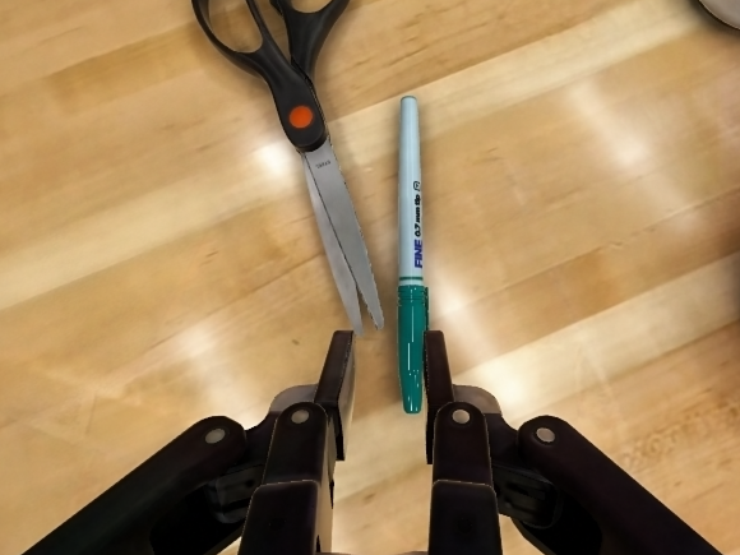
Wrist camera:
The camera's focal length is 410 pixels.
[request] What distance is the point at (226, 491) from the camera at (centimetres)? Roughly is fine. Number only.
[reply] 10
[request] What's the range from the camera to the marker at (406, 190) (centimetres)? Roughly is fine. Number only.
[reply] 18
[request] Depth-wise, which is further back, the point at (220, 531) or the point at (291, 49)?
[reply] point at (291, 49)
